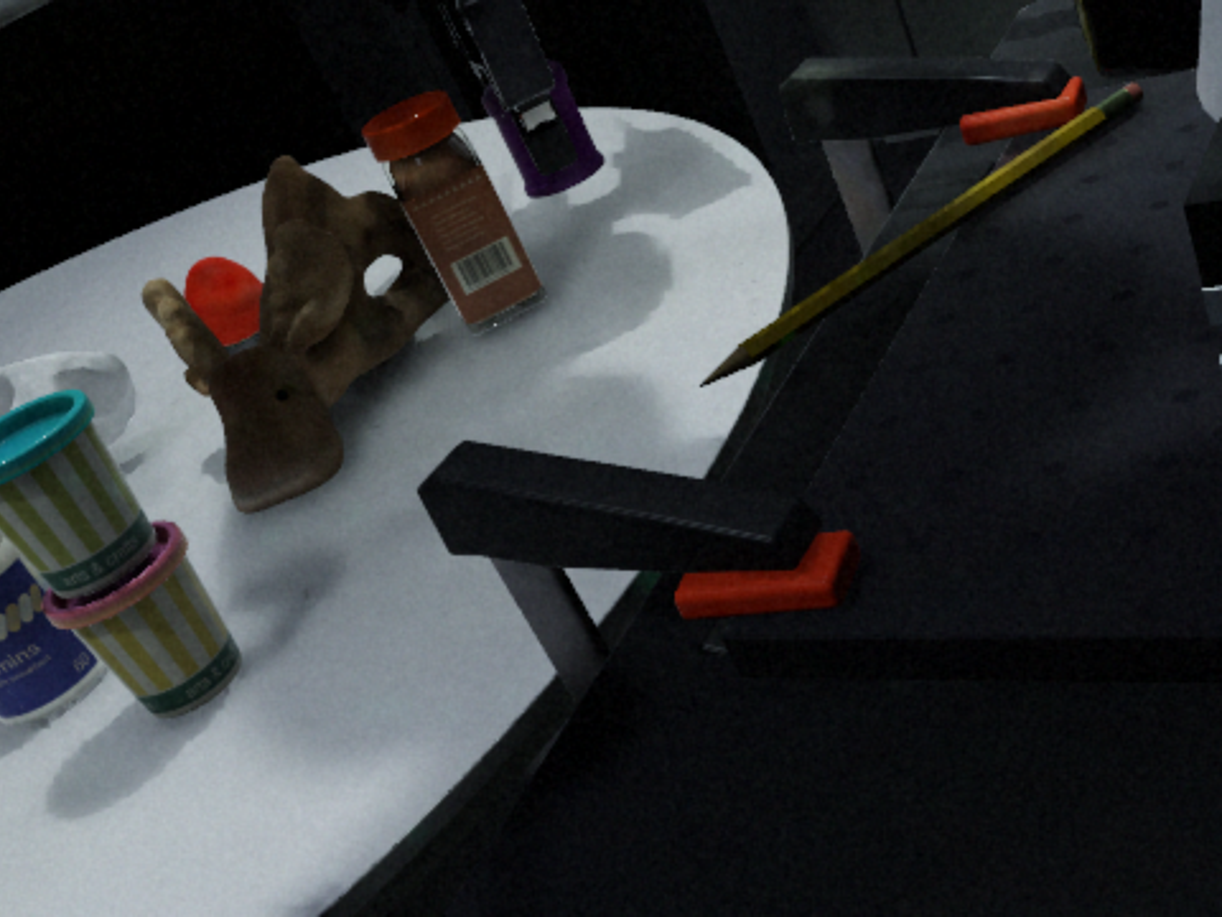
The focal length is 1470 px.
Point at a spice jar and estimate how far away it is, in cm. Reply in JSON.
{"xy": [490, 261], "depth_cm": 70.0}
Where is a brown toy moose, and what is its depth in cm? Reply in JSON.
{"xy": [301, 360], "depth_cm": 64.8}
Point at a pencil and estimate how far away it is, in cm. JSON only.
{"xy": [871, 266], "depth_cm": 44.8}
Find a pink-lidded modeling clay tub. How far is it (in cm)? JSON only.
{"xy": [194, 645], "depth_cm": 50.6}
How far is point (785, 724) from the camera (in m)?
0.32
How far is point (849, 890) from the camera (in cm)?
27.1
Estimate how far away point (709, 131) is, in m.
0.85
